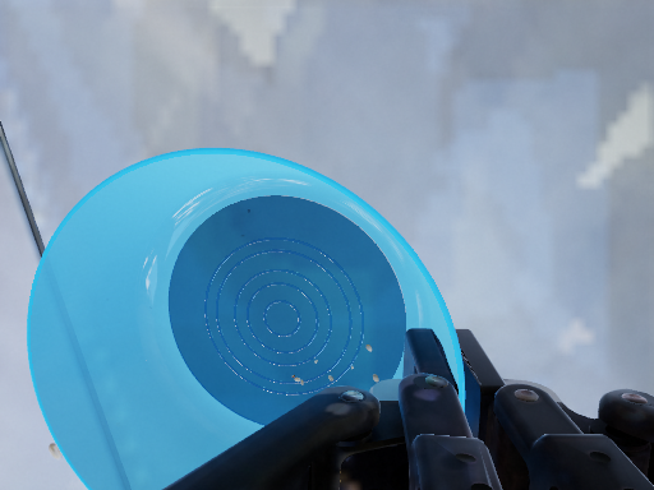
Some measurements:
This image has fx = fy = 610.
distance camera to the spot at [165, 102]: 229 millimeters
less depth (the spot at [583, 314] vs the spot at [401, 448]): the spot at [401, 448]
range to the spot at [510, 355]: 221 millimeters
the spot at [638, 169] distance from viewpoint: 198 millimeters
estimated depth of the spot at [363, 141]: 215 millimeters
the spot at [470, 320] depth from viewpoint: 221 millimeters
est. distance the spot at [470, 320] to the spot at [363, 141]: 76 millimeters
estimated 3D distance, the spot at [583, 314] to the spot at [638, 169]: 53 millimeters
